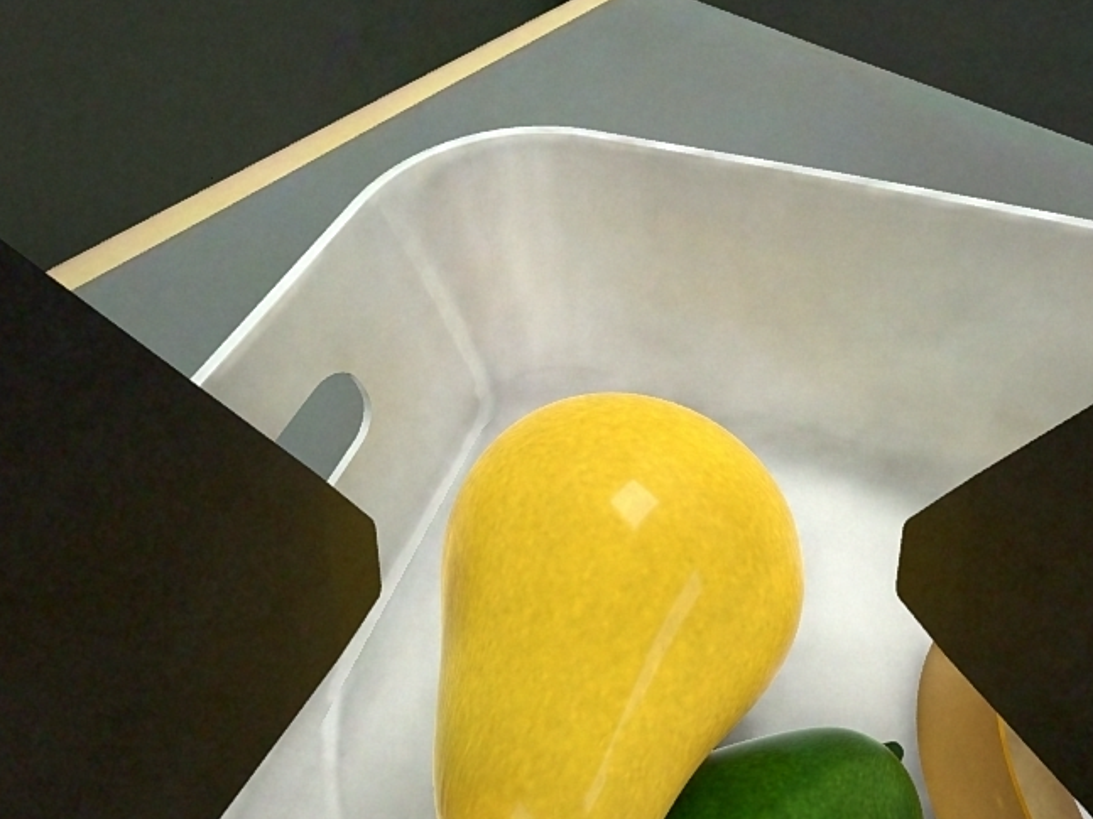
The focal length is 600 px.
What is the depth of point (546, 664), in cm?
8.9
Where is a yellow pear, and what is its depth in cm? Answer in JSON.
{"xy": [587, 669], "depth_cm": 8.8}
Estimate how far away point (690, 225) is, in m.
0.145
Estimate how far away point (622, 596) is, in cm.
9.2
